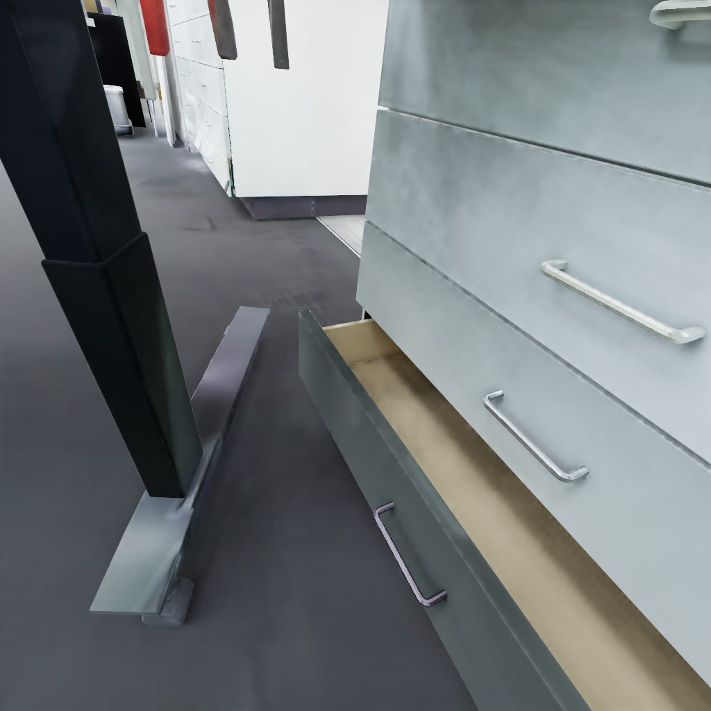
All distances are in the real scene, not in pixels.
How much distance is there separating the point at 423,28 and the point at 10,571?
83.5 centimetres

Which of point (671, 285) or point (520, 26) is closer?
point (671, 285)

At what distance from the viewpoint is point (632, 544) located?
0.28 m

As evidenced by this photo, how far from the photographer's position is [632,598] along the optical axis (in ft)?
0.96

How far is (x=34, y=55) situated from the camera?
21.6 cm

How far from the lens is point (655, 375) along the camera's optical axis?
0.810 ft

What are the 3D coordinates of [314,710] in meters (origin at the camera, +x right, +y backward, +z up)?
(-0.047, -0.413, -0.406)

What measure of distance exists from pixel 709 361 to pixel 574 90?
0.669ft

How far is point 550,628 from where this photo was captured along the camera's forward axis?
1.244ft

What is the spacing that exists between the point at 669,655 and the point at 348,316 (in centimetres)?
90.3

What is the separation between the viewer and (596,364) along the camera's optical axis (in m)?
0.28

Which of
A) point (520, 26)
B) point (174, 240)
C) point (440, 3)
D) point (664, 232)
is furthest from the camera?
point (174, 240)

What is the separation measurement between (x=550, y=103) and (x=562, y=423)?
0.843 feet

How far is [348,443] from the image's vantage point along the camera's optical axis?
0.52 m

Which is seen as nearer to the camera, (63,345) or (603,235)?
(603,235)

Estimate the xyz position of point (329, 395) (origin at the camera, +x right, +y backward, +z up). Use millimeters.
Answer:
(-40, -549, -61)

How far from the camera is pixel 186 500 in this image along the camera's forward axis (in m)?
0.50
